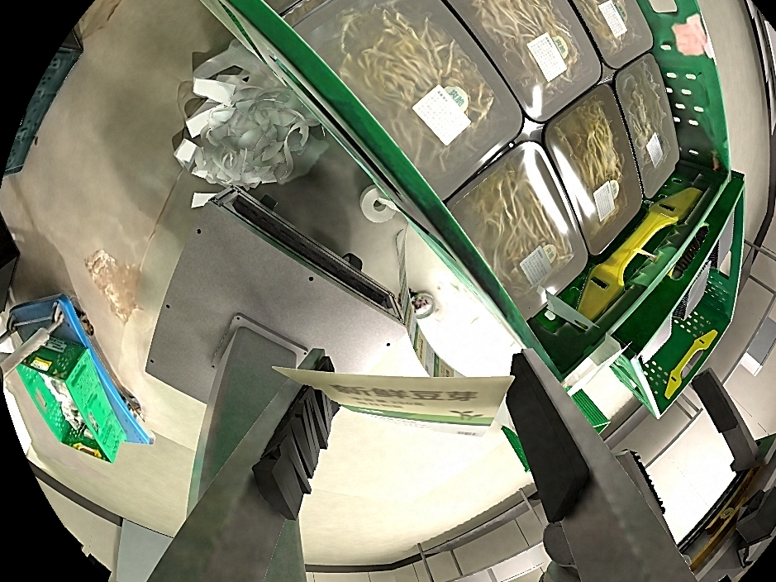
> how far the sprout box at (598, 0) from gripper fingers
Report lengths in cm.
About 38.2 cm.
